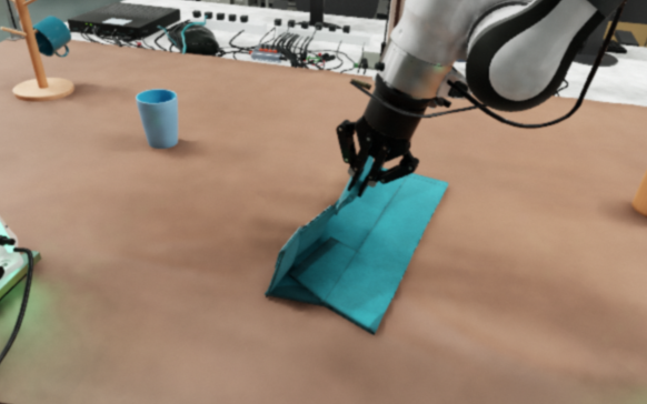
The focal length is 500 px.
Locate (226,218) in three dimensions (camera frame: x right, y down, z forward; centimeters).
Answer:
(-16.5, 2.7, 85.2)

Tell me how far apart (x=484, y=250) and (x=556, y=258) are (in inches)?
4.55

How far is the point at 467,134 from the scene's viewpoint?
3.865 ft

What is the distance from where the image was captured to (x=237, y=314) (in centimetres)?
66.9

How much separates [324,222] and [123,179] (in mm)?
426

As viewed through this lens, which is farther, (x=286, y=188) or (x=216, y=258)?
(x=286, y=188)

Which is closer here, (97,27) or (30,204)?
(30,204)

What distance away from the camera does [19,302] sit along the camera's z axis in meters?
0.671

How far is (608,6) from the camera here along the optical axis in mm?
467

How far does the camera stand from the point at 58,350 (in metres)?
0.609

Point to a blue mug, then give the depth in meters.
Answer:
[59,33], 1.228 meters

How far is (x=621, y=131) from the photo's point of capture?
1.239 m

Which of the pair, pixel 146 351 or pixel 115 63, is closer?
pixel 146 351

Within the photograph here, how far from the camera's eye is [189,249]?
2.555ft

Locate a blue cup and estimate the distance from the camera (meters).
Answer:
[160,118], 1.002 meters

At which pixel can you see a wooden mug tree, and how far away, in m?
(45, 90), 1.241 m

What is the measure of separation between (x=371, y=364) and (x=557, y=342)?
0.252m

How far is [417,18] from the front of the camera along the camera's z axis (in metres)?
0.577

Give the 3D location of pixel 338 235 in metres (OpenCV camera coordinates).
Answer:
(0.024, 0.054, 0.802)

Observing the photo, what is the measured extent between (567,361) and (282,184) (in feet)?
1.823
